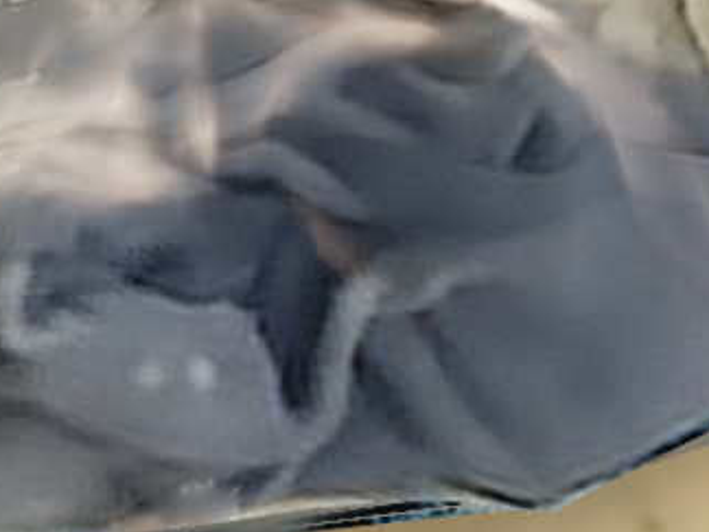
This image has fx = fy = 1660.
the dark grey rag seen at <274, 287> depth value (cm): 24.7
distance from camera to the surface at <38, 425> (cm): 23.4
farther item, the surface at <686, 5> vs the surface at <62, 412>: surface at <686, 5>
the surface at <152, 187> camera depth (cm): 25.8
range to the surface at <611, 432> (cm): 24.0
distance from camera to the surface at <184, 193> (cm): 25.8
